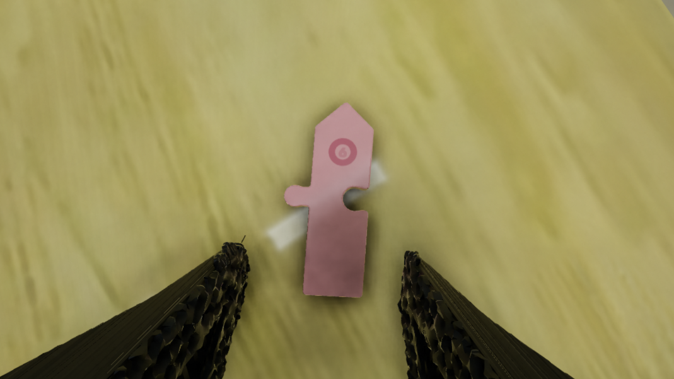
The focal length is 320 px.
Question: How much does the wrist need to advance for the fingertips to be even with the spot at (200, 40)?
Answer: The spot at (200, 40) is 7 centimetres ahead.

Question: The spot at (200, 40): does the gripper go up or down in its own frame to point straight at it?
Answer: Move the gripper up.

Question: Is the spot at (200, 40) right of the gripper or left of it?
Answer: For the spot at (200, 40), it's left.

